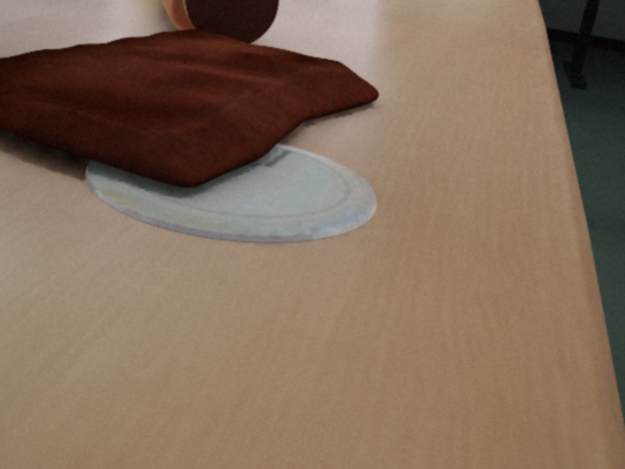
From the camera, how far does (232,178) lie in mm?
207

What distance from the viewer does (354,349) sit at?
14.4 cm

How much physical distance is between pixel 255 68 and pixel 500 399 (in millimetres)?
174

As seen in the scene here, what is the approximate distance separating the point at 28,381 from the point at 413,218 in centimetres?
10.9

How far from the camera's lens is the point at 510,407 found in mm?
134

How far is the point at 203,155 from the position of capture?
0.200 m

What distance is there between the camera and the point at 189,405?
0.123 m

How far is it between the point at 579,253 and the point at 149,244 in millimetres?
99

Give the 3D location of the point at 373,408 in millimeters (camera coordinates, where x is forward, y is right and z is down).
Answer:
(128, 9, 26)

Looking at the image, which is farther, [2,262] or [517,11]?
[517,11]

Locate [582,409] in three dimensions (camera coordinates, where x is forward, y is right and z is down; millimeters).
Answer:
(136, 43, 28)

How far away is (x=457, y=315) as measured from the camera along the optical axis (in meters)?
0.161

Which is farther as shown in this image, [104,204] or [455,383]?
[104,204]

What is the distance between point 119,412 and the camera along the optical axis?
0.119 metres

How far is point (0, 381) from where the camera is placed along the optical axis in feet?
0.398

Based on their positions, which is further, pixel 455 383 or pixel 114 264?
pixel 114 264

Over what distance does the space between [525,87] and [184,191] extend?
0.229m
